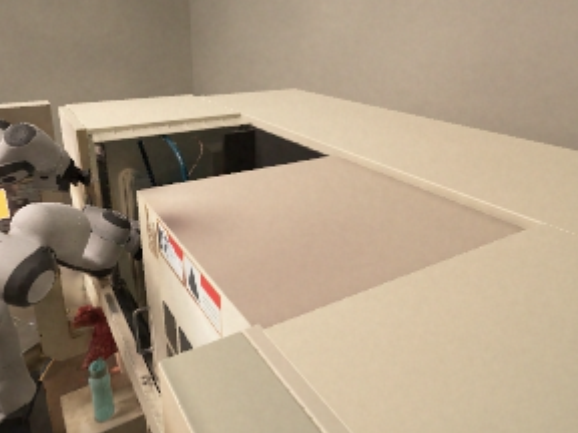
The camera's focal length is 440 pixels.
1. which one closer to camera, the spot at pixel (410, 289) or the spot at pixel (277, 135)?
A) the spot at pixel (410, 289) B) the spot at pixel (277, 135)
A
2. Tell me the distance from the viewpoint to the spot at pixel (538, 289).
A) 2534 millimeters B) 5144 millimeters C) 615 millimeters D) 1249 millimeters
C
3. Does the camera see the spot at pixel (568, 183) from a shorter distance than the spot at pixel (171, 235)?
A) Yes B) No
B
